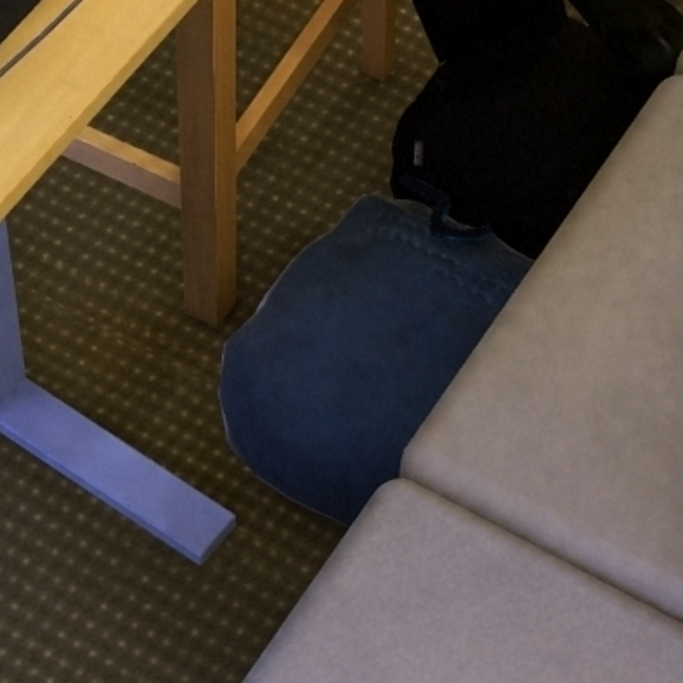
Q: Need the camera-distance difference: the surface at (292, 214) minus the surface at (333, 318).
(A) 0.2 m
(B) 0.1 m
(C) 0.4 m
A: (C)
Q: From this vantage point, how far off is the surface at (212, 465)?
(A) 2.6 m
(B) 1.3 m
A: (A)
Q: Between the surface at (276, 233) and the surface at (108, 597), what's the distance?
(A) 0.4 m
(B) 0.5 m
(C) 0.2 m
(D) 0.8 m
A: (B)
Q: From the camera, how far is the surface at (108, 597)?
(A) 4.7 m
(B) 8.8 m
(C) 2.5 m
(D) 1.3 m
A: (C)
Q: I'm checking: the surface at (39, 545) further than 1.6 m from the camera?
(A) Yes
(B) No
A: (A)
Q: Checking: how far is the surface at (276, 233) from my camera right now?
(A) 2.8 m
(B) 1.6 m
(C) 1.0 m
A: (A)
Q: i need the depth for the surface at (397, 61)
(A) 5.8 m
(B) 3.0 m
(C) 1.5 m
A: (B)
